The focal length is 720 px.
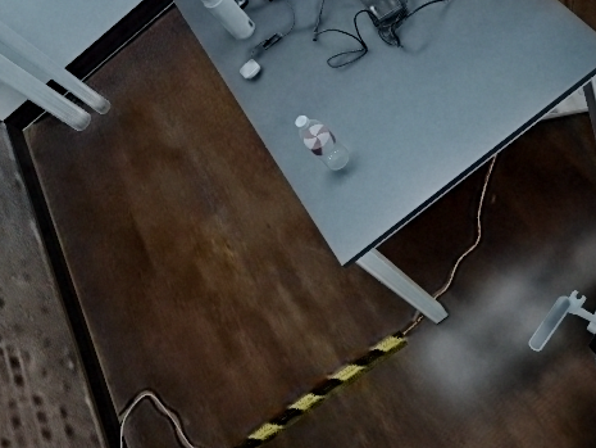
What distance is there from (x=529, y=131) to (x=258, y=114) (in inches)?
40.47

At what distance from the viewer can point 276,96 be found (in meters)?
2.054

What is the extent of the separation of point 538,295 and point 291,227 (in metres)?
0.988

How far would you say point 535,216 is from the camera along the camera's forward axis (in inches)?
93.65

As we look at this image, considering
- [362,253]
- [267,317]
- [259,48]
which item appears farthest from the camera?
[267,317]

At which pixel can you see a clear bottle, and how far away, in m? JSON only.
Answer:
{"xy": [326, 152], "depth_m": 1.772}

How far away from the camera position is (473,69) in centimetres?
177.7

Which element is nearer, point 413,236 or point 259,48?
point 259,48

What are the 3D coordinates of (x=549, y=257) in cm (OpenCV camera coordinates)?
(81.6, 10.8, 230.9)

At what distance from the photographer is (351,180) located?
183.1 cm

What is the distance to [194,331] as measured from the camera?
2868mm

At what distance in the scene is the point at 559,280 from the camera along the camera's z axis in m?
2.268

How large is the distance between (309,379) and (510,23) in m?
1.403

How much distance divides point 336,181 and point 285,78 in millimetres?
398

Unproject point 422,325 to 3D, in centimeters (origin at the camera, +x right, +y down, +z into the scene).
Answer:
(42.1, 34.2, 243.3)

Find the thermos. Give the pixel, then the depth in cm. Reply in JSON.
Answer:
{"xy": [232, 21], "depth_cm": 211.4}

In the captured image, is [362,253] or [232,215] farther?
[232,215]

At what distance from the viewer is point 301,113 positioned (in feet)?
6.519

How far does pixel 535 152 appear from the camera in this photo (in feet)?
8.064
